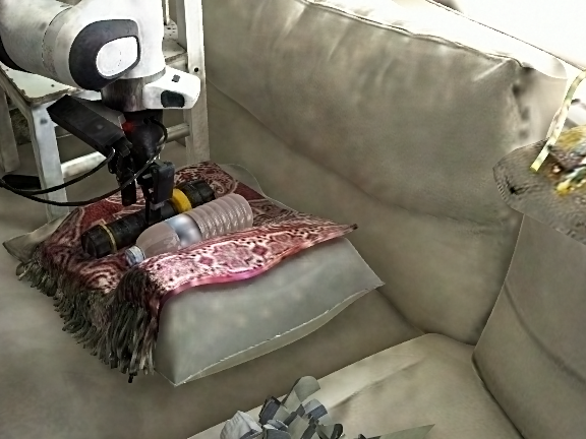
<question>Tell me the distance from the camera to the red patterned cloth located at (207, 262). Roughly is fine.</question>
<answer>1.3 m</answer>
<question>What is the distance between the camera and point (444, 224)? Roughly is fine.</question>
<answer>1.4 m</answer>
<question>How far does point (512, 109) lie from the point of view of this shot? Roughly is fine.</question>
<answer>1.3 m</answer>
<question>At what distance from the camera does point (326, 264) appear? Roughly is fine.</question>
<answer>1.4 m</answer>
